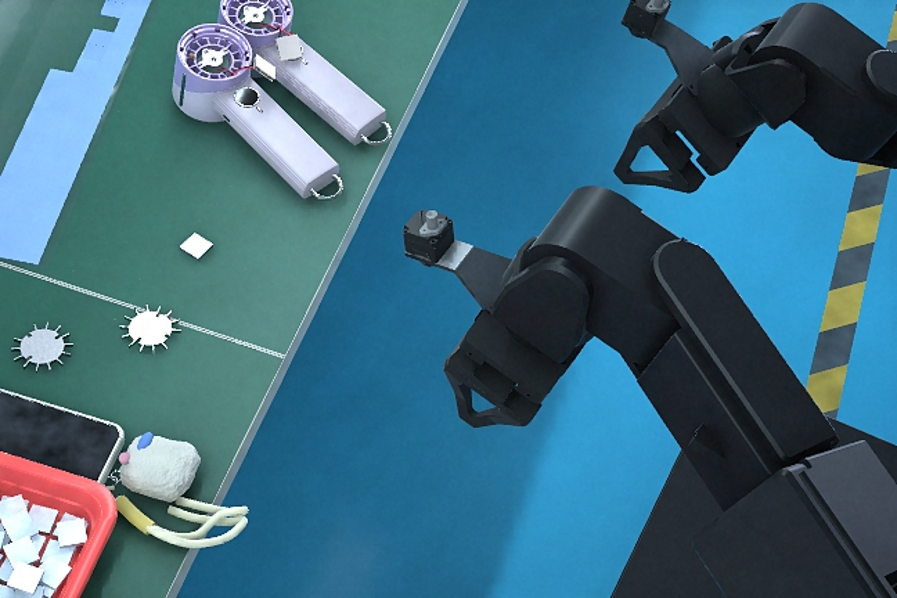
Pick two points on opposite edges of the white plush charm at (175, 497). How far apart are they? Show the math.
Actual span ≈ 9.8 cm
Endpoints: (127, 449), (221, 543)
Span in pixels = √((221 − 127)² + (543 − 449)²) = 133 px
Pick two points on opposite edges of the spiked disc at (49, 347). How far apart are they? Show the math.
Actual span ≈ 4.8 cm
Endpoints: (11, 351), (73, 345)
Span in pixels = √((73 − 11)² + (351 − 345)²) = 62 px
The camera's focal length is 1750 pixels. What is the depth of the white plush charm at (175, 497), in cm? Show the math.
Distance from the camera = focal length × actual span ÷ span in pixels = 1750 × 9.8 ÷ 133 = 128.9 cm
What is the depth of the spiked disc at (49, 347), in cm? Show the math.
Distance from the camera = focal length × actual span ÷ span in pixels = 1750 × 4.8 ÷ 62 = 135.5 cm
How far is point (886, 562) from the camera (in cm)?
94.6
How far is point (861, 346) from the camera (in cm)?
230.2
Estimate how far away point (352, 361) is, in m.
2.234
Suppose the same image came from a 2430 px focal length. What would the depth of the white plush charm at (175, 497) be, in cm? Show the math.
Distance from the camera = focal length × actual span ÷ span in pixels = 2430 × 9.8 ÷ 133 = 179.1 cm
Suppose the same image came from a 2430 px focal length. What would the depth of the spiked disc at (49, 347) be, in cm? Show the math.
Distance from the camera = focal length × actual span ÷ span in pixels = 2430 × 4.8 ÷ 62 = 188.1 cm
